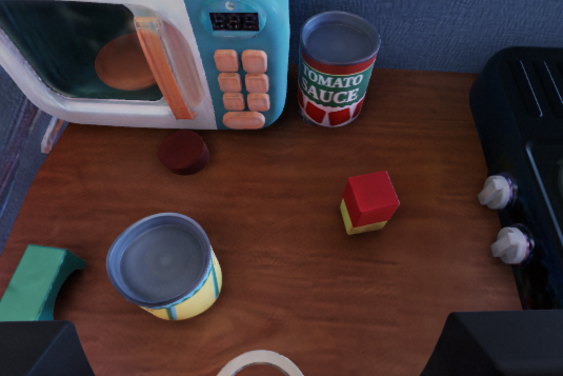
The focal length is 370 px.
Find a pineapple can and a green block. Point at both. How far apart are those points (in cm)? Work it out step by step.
Pineapple can: at (162, 283), depth: about 24.1 cm
Green block: at (37, 272), depth: about 25.9 cm
Offset across the image: about 9.4 cm
Depth offset = 25.9 - 24.1 = 1.8 cm
Straight-line distance = sqrt(offset across the image^2 + depth offset^2) = sqrt(9.4^2 + 1.8^2) = 9.6 cm
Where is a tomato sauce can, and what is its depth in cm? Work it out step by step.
Pixel: (332, 42)
Edges: (337, 127), (340, 11)
Size in pixels = sqrt((340 - 337)^2 + (127 - 11)^2) = 116 px
Physical size: about 10.3 cm
Distance = focal length * physical size / size in pixels = 370 * 10.3 / 116 = 32.9 cm
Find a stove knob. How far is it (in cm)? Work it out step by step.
Pixel: (496, 185)
Edges: (488, 207), (503, 176)
Size in pixels = sqrt((503 - 488)^2 + (207 - 176)^2) = 34 px
Physical size: about 2.9 cm
Distance = focal length * physical size / size in pixels = 370 * 2.9 / 34 = 31.6 cm
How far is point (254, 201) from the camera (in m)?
0.325
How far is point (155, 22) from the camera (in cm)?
25.4
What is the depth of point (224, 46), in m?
0.267
